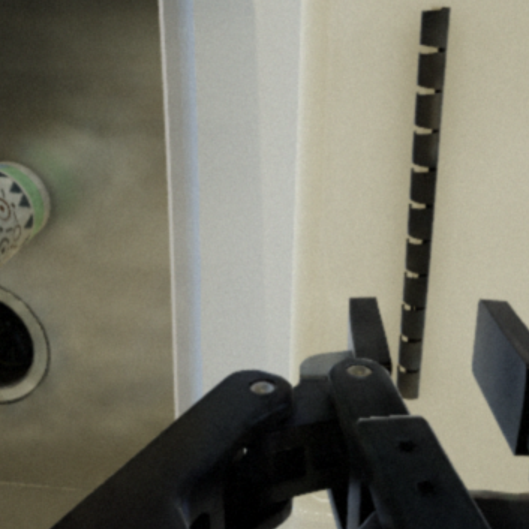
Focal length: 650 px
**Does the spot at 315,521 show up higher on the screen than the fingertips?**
no

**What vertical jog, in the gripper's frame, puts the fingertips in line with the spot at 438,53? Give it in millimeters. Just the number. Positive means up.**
+68

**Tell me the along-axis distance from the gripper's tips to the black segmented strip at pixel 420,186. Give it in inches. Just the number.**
4.0

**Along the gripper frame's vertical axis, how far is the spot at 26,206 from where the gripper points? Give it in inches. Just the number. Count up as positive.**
-1.5

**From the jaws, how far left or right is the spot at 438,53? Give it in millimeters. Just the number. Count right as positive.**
+20

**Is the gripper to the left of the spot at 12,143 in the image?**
no

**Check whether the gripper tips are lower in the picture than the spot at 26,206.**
yes

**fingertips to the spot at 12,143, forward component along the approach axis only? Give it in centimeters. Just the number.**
32.3

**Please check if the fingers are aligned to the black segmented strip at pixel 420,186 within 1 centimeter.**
no

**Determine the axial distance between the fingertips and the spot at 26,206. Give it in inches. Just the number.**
11.2

